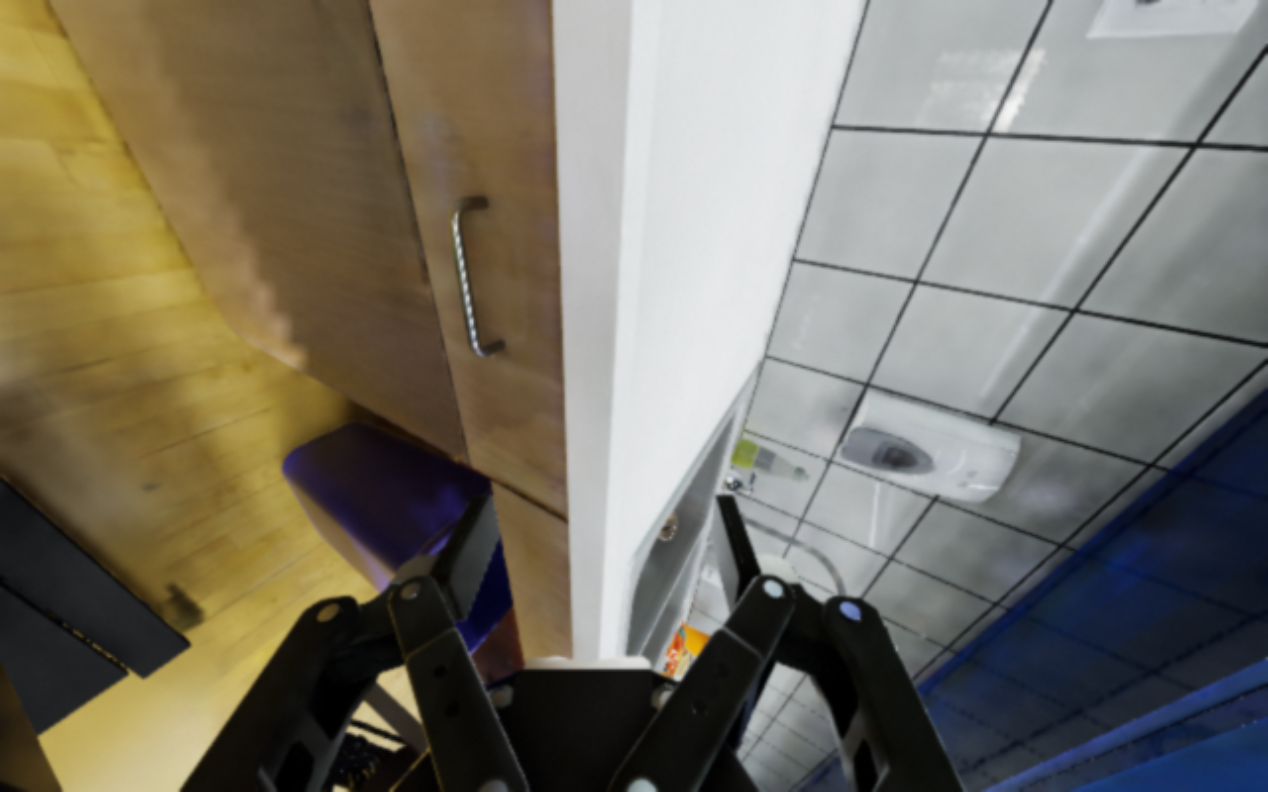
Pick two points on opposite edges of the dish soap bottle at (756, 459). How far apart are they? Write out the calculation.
Actual size ≈ 13.2 cm
Endpoints: (735, 449), (792, 477)
Size in pixels = √((792 − 735)² + (477 − 449)²) = 64 px
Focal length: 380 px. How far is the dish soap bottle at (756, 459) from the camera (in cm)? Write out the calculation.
Depth = focal length × actual size / size in pixels = 380 × 13.2 / 64 = 78.4 cm
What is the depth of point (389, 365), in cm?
41.1
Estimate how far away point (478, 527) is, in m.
0.134
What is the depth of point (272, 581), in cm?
91.0
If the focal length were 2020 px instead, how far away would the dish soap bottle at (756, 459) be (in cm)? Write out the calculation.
Depth = focal length × actual size / size in pixels = 2020 × 13.2 / 64 = 416.6 cm
